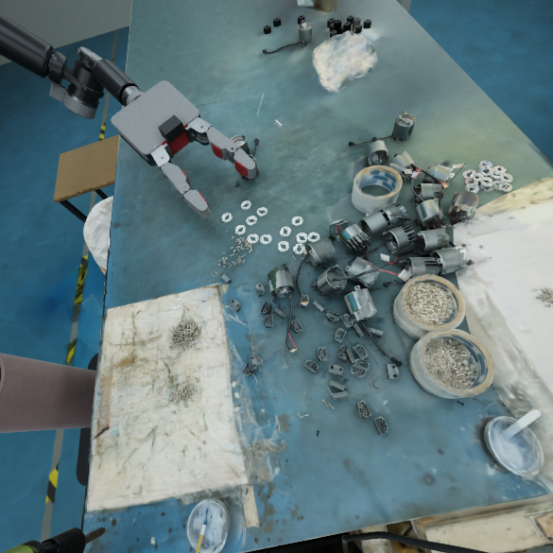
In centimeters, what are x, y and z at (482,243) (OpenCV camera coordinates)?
(38.1, -6.1, 51.8)

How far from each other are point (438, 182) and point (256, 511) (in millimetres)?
666

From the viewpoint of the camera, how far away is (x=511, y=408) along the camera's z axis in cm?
40.6

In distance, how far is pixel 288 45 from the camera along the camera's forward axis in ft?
3.05

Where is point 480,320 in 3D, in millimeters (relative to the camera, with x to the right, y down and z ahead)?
(340, 74, 463)

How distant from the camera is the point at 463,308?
430mm

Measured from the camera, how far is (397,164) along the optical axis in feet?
1.97

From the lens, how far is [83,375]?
735 millimetres

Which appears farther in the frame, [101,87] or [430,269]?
[101,87]

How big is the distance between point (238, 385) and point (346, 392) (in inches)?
7.09

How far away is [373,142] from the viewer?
0.64 metres

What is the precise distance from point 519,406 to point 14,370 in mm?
909

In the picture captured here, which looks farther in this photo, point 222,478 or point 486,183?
point 486,183

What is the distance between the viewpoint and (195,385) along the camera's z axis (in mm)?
483

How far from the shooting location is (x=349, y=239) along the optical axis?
53.0 cm

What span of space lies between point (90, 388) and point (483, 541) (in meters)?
0.87

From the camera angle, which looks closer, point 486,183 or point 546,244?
point 546,244
